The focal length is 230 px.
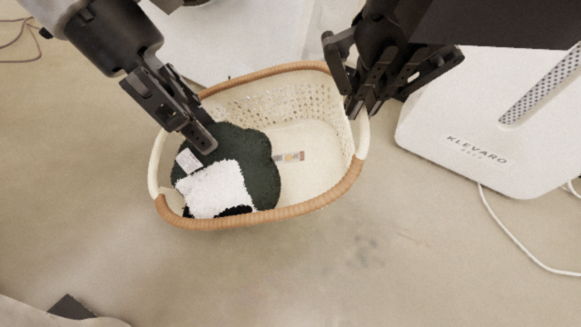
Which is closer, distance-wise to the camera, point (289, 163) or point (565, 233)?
point (289, 163)

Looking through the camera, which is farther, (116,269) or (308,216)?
(308,216)

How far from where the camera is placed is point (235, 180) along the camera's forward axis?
28.2 centimetres

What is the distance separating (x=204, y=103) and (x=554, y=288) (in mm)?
733

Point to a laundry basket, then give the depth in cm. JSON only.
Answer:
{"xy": [304, 164], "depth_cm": 39.2}

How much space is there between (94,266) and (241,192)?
0.227 metres

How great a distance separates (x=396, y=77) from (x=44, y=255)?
478mm

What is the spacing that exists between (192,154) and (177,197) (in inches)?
3.68

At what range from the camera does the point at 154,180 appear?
31.7 cm

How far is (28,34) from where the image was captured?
65.0 centimetres

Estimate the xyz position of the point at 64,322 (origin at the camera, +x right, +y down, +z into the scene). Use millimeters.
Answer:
(-165, 116, 167)

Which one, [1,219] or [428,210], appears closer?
[1,219]

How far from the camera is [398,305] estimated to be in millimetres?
353

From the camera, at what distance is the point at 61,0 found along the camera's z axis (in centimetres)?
18.6

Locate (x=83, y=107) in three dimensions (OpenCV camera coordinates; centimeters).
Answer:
(-45.3, -12.2, 50.0)

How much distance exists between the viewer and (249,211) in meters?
0.284

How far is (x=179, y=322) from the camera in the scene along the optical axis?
0.285 m

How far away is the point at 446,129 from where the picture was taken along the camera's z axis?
54.9 cm
